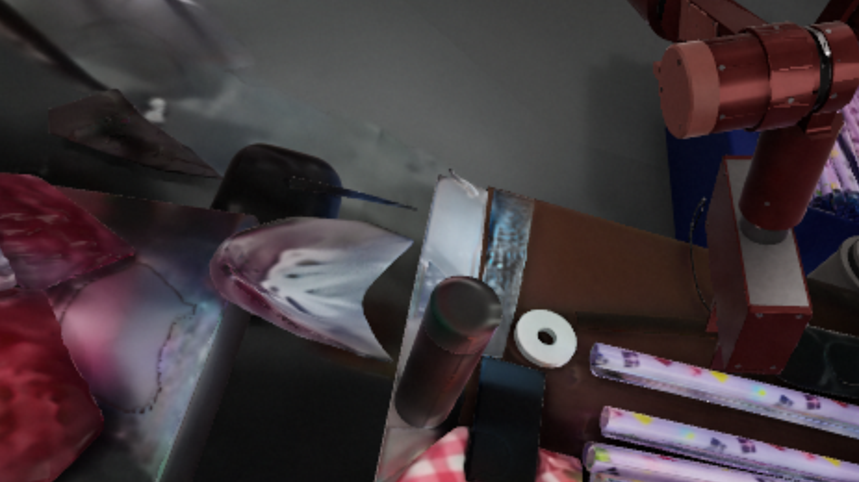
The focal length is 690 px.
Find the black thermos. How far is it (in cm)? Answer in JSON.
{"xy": [440, 369], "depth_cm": 64.2}
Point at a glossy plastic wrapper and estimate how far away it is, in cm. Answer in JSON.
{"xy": [294, 254], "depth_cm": 93.2}
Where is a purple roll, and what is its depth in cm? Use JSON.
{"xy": [731, 445], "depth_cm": 82.5}
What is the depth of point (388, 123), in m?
2.11
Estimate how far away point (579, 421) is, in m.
0.82
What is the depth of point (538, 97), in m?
2.41
